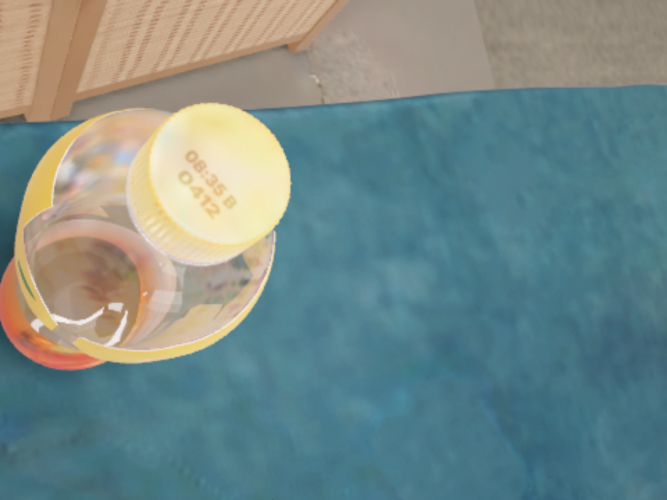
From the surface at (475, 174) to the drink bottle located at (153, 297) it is 0.337 m.
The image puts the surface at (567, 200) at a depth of 0.494 m.
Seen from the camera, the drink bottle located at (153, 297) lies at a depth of 0.155 m.
